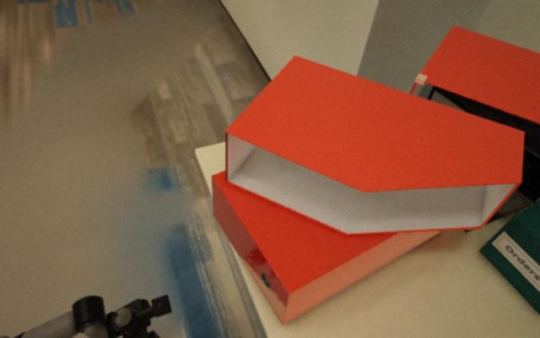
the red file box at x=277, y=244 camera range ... 0.58 m
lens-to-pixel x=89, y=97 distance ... 2.08 m
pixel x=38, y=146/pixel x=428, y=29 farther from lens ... Pixel x=38, y=146
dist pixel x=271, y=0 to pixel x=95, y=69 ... 1.07 m
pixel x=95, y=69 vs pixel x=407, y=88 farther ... Pixel x=95, y=69
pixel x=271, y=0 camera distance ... 2.04 m
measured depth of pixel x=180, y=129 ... 1.98 m
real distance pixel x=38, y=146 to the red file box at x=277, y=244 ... 1.66 m
